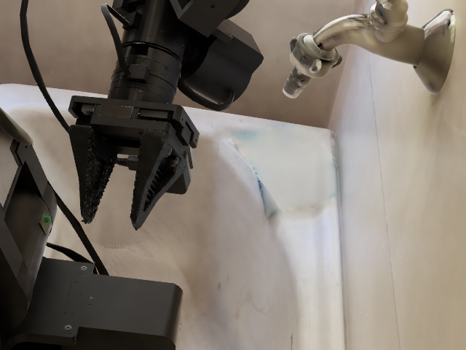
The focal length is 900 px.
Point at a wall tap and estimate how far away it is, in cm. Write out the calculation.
Location: (392, 38)
Edge pixels: (339, 18), (452, 54)
Apparent span = √((452 - 339)² + (54 - 18)²) = 119 px
Actual span ≈ 7.5 cm
Distance from the camera = focal length · actual span / apparent span = 900 · 7.5 / 119 = 56.7 cm
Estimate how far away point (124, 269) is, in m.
1.036
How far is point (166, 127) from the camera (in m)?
0.736
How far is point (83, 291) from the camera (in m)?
0.459
